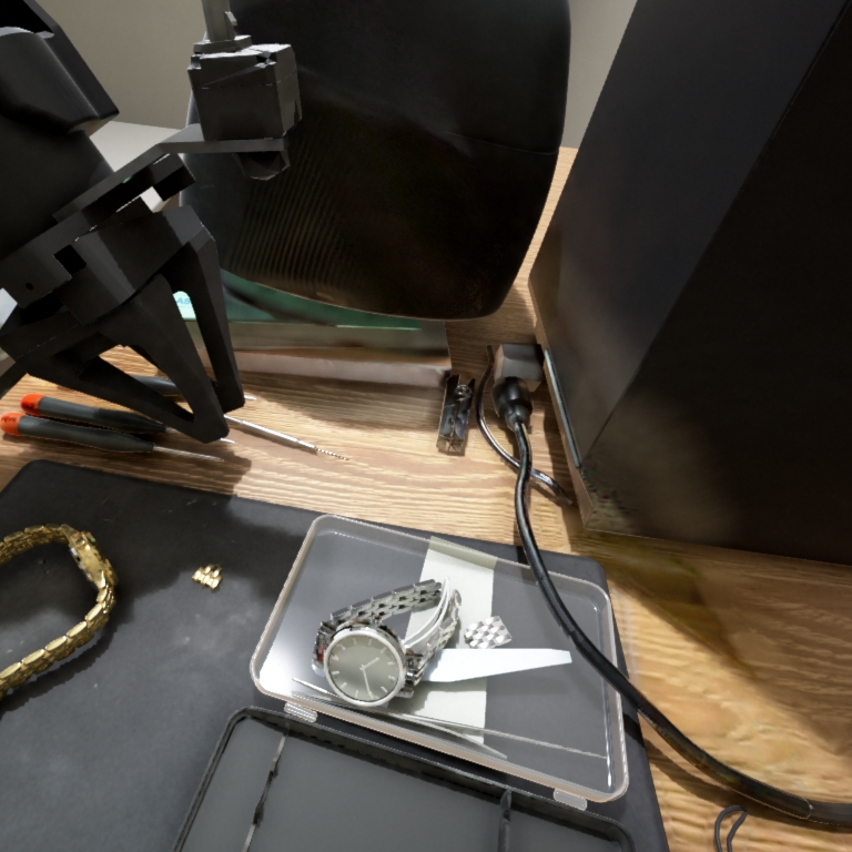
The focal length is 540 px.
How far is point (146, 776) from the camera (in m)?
0.163
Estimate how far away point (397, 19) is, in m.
0.223
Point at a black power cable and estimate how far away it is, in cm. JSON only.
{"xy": [511, 407], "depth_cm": 29.6}
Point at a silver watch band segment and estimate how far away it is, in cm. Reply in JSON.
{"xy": [488, 637], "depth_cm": 20.0}
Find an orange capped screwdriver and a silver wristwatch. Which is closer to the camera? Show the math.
Orange capped screwdriver: at (22, 423), depth ≈ 26.2 cm
Silver wristwatch: at (381, 656), depth ≈ 17.4 cm
Depths: 17.4 < 26.2
Closer to the camera: silver wristwatch
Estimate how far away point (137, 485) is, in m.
0.247
